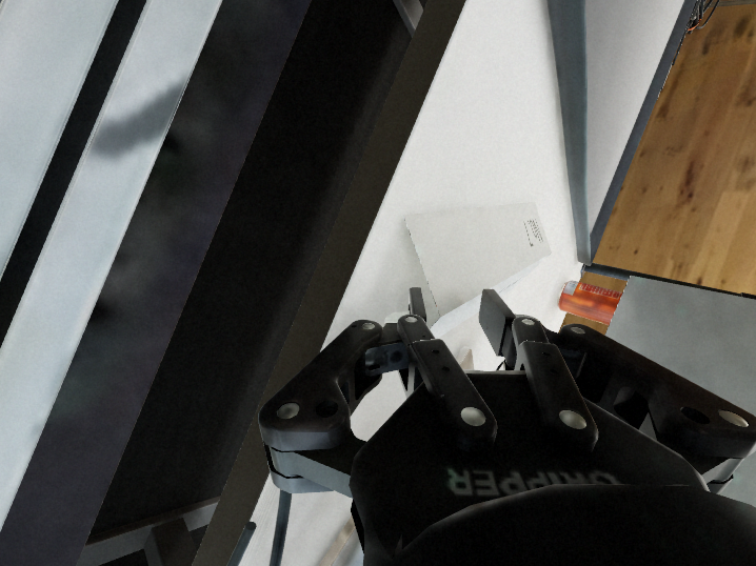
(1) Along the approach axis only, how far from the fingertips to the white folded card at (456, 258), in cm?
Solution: The fingertips would come level with the white folded card at (456, 258) after a forward move of 1.4cm.
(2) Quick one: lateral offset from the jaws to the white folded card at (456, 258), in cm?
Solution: To line the gripper up with the white folded card at (456, 258), it needs to move 0.5cm to the right.
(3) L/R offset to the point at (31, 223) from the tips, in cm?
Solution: To line the gripper up with the point at (31, 223), it needs to move 23.2cm to the left.
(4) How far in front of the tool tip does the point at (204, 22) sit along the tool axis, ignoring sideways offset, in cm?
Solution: The forward offset of the point at (204, 22) from the gripper's fingertips along the approach axis is 8.0cm.
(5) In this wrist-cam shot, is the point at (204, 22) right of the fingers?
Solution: no
